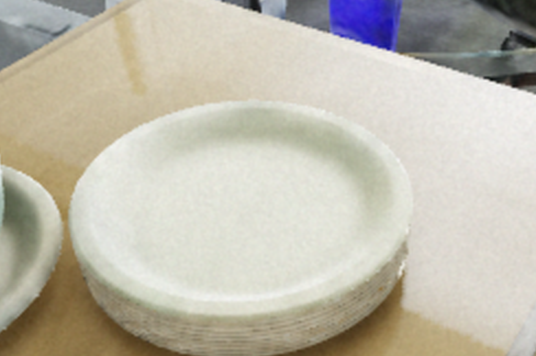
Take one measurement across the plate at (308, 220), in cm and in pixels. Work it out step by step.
Actual size ≈ 22.0 cm
Edge pixels: (68, 210), (412, 210)
Size in the image = 412 - 68 = 344 px
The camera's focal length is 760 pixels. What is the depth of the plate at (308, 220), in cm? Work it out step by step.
Distance from the camera = focal length * actual size / size in the image = 760 * 22.0 / 344 = 48.6 cm
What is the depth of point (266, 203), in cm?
51.6
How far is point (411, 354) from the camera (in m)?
0.47
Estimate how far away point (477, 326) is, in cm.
48.3
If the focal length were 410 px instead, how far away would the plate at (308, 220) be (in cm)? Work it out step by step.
Distance from the camera = focal length * actual size / size in the image = 410 * 22.0 / 344 = 26.2 cm
